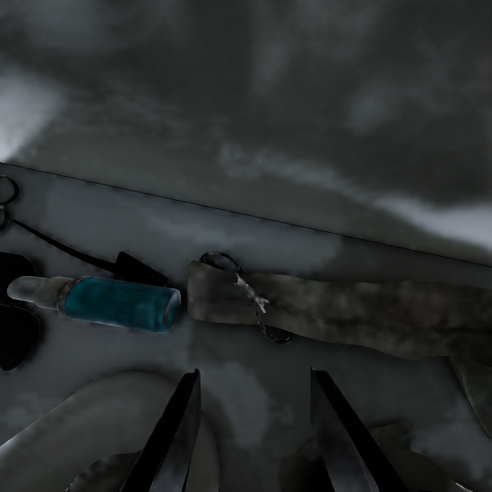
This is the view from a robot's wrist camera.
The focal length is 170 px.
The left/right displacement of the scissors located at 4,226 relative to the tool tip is 188 millimeters to the left.
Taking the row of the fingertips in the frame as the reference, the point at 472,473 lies below it.
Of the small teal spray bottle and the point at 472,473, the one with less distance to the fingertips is the small teal spray bottle.
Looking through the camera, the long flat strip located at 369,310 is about 107 millimeters away.
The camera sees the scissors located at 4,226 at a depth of 132 millimeters.
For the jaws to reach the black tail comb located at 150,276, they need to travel 73 millimeters to the left, 41 millimeters up and 51 millimeters forward.
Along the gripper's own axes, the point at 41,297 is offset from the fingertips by 126 millimeters to the left, 31 millimeters up and 30 millimeters forward.
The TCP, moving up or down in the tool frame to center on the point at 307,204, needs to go 85 millimeters up.
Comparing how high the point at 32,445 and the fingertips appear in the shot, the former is lower.
